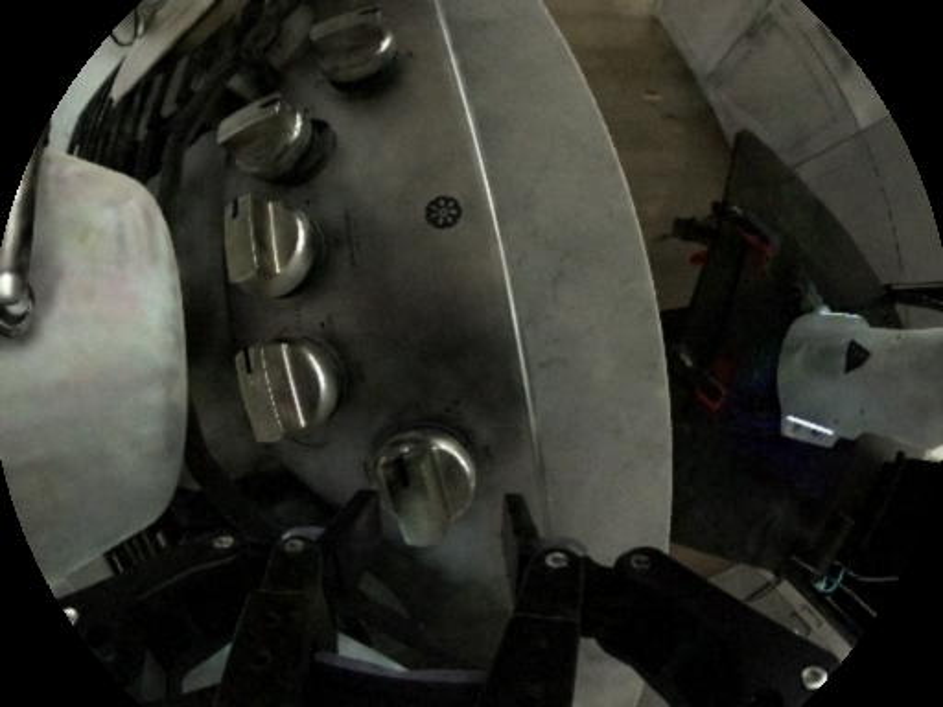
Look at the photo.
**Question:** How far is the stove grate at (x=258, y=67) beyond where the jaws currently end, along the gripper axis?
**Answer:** 0.021 m

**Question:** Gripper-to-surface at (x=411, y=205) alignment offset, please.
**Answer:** 0.016 m to the left; 0.123 m up

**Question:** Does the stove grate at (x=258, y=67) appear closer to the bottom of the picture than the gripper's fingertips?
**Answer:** no

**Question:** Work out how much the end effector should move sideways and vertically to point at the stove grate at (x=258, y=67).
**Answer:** 0.121 m to the left; 0.234 m up

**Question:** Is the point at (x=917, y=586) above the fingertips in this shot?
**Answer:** no

